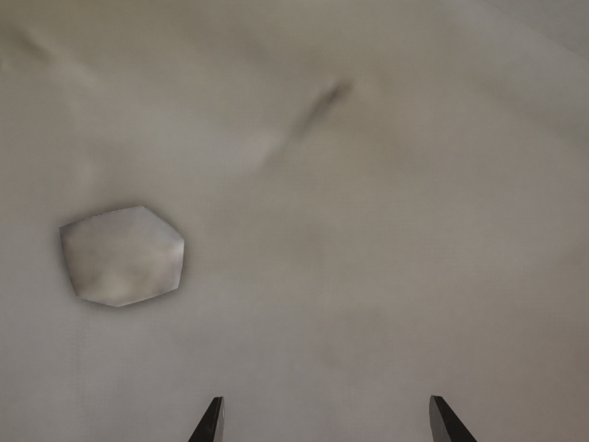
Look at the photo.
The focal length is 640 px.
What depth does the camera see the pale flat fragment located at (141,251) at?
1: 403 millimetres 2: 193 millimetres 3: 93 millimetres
2
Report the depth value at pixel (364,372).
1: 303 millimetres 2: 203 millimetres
2
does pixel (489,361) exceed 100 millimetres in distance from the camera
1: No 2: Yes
2
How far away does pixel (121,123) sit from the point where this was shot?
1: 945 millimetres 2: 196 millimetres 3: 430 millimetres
2
